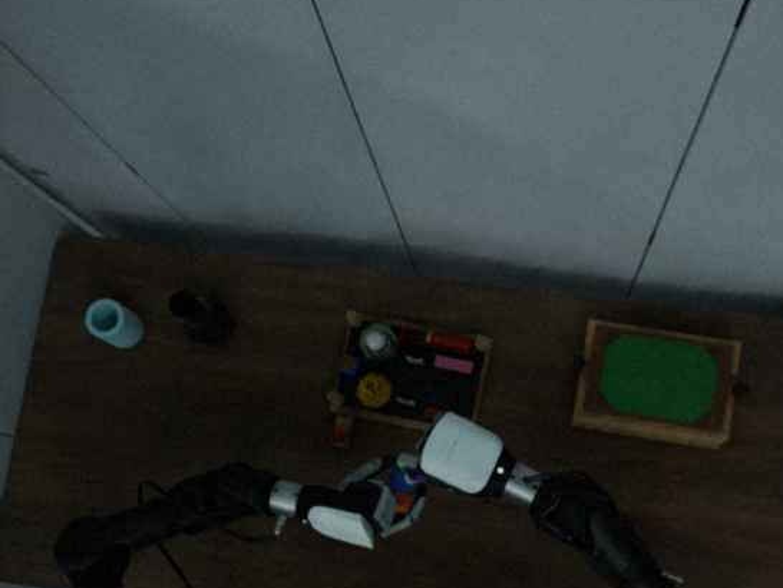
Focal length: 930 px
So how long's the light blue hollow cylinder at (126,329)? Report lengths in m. 0.10
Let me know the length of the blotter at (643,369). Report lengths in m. 0.21
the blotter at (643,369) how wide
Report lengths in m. 0.13
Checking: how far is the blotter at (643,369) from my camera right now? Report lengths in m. 1.41
